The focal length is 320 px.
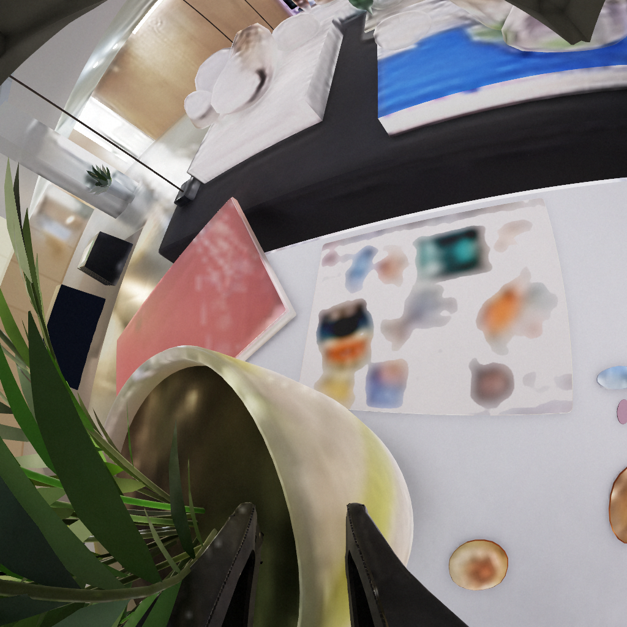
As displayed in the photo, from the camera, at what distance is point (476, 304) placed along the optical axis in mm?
207

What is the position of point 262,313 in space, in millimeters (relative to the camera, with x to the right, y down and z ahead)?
(-50, 0, 318)

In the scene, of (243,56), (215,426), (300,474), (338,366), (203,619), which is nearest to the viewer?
(203,619)

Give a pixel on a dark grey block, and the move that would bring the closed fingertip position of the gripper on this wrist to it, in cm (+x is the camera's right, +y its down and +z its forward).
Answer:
(191,190), offset (-27.7, -34.3, 58.5)

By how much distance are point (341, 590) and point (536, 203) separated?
0.27m

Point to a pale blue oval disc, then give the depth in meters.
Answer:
(611,377), 0.133 meters

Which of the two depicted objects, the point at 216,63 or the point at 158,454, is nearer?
the point at 158,454

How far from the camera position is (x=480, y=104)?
285mm

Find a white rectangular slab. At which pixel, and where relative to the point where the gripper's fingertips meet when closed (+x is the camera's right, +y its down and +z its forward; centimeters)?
(232, 100), offset (-14.9, -46.6, 42.3)

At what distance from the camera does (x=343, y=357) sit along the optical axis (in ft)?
0.84

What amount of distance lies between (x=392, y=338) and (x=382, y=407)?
5.2 cm

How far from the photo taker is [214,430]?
12.8 cm

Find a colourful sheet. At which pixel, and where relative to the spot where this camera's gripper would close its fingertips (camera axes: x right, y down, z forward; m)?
[491, 329], offset (0.123, -0.051, 0.110)

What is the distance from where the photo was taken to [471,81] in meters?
0.27

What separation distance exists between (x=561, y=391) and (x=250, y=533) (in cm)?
18.7

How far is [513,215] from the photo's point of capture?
208mm

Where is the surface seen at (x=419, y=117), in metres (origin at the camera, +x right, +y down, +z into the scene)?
(0.128, -0.236, 0.327)

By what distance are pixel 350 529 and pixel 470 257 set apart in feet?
0.69

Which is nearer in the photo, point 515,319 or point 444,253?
point 515,319

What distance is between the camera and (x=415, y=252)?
0.25 m

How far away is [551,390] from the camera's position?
6.18 inches
